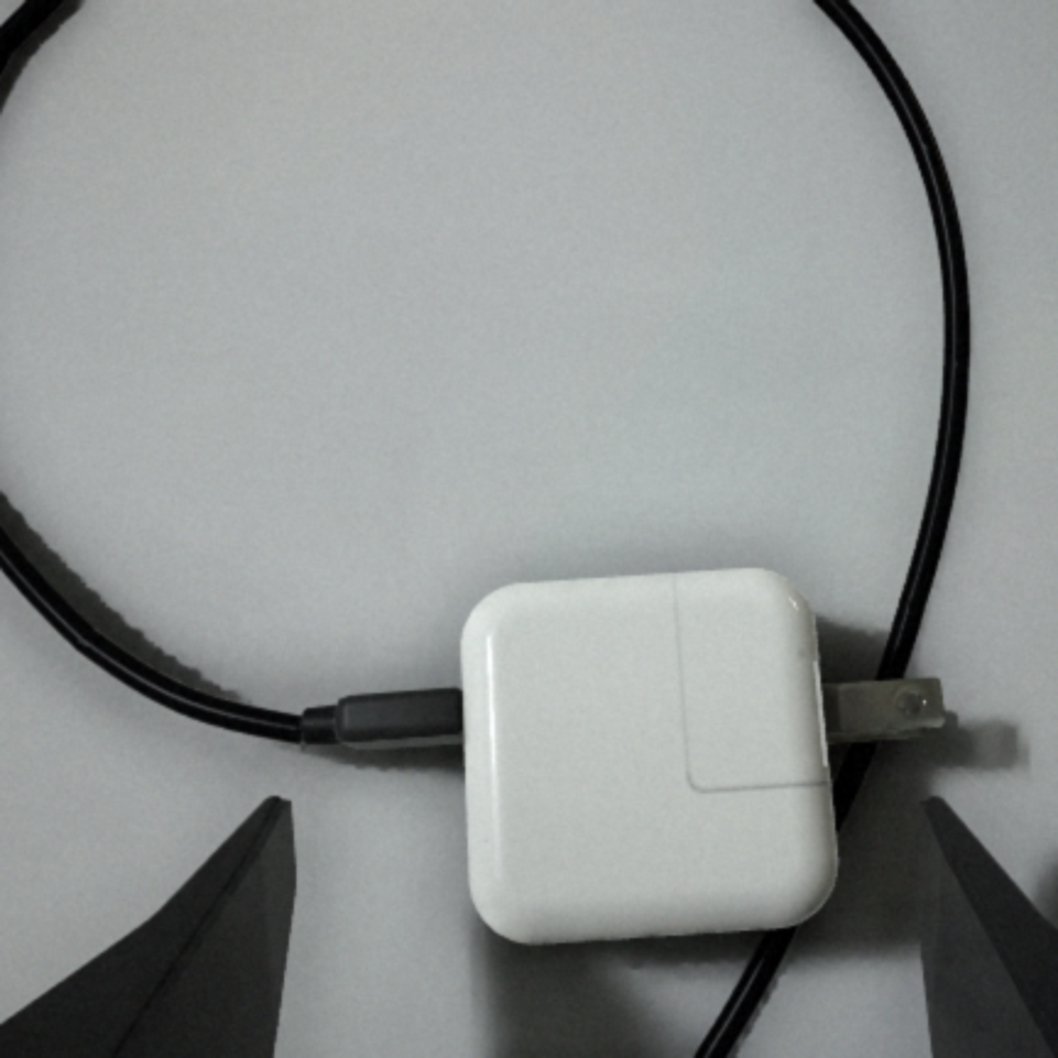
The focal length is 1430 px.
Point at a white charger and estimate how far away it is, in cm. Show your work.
Location: (596, 767)
Endpoints: (691, 570), (715, 932)
Span in pixels = √((715 - 691)² + (932 - 570)²) = 363 px
Physical span ≈ 4.4 cm
Distance from the camera = focal length × physical span / span in pixels = 1430 × 4.4 / 363 = 17.3 cm
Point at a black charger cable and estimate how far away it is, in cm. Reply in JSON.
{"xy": [15, 557], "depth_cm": 20.2}
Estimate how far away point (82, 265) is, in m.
0.217
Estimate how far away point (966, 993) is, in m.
0.148
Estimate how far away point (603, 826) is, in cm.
17.4
